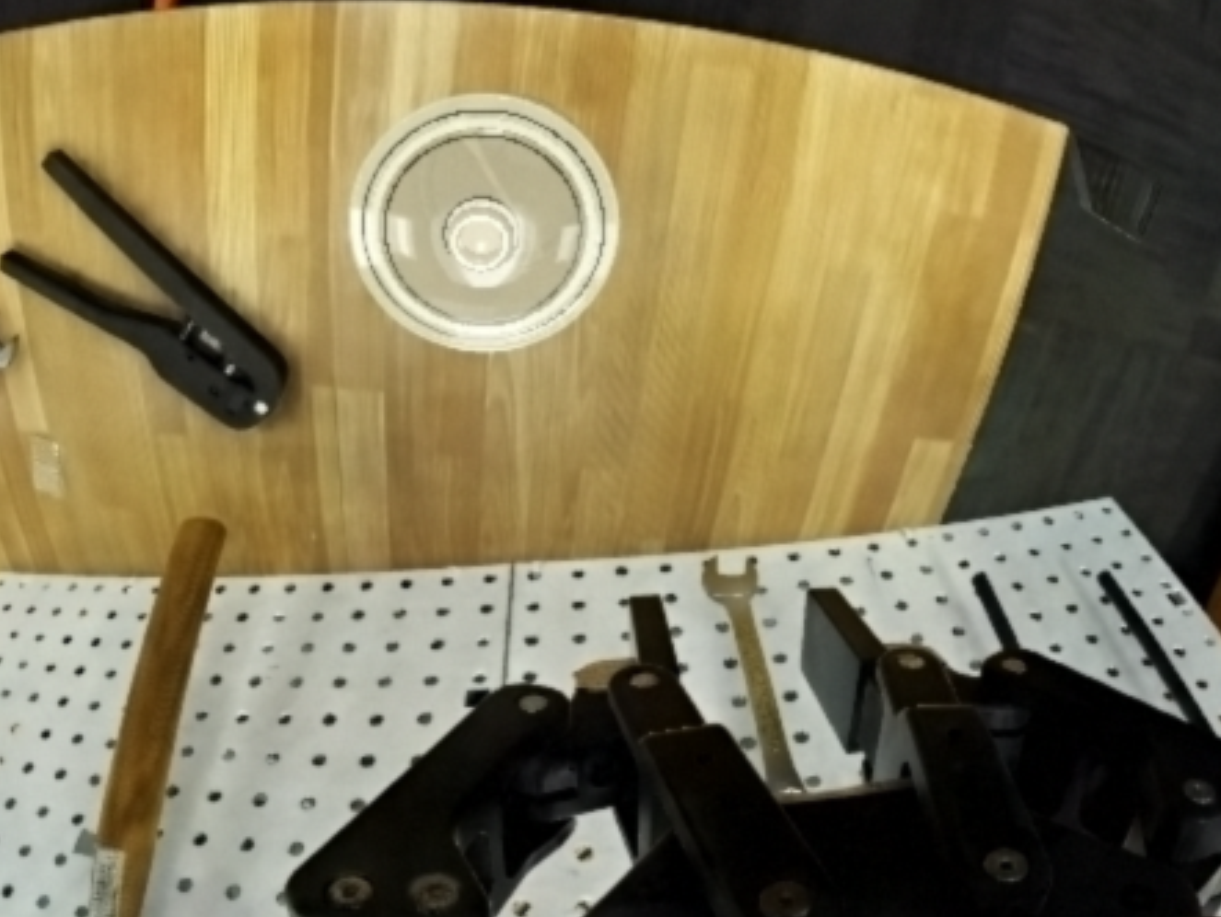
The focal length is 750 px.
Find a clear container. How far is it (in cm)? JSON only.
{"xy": [470, 194], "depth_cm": 23.2}
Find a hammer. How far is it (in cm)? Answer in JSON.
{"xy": [178, 639], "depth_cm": 30.6}
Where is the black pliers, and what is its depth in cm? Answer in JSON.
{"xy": [214, 341], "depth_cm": 35.6}
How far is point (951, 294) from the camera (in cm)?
35.7
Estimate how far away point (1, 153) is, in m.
0.303
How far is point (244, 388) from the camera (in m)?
0.367
